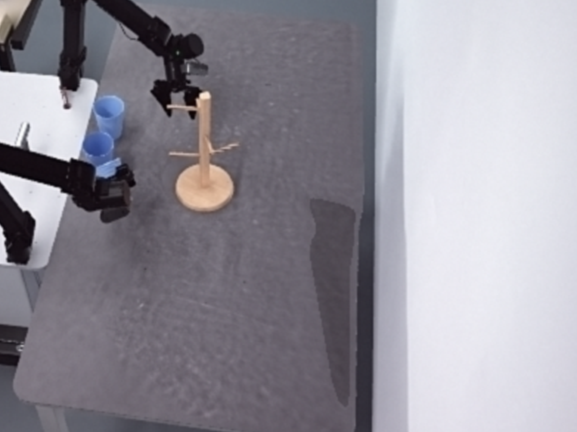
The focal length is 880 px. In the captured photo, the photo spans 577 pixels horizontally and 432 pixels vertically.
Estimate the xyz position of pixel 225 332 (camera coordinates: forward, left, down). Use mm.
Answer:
(2126, 153, 280)

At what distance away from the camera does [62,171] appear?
75.87 inches

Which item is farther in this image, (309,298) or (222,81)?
(222,81)

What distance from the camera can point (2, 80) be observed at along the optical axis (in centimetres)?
256.3

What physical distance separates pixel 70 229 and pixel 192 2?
6.561ft

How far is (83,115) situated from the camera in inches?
98.58

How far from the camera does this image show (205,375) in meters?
2.056

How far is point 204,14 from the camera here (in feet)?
9.168

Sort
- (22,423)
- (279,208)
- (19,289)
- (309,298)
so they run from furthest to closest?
(22,423) > (19,289) > (279,208) > (309,298)

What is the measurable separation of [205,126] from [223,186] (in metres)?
0.258

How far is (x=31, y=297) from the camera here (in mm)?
2633

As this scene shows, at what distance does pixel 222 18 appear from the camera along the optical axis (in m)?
2.788

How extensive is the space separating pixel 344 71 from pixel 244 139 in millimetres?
416

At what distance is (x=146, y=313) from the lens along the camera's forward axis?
7.008ft

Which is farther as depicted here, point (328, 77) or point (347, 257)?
point (328, 77)

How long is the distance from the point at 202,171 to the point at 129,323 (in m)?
0.449

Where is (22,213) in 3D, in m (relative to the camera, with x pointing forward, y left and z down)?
(2.091, 0.648, -0.005)

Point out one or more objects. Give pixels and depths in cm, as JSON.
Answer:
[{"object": "wooden mug tree", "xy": [197, 195], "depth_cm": 234.1}]
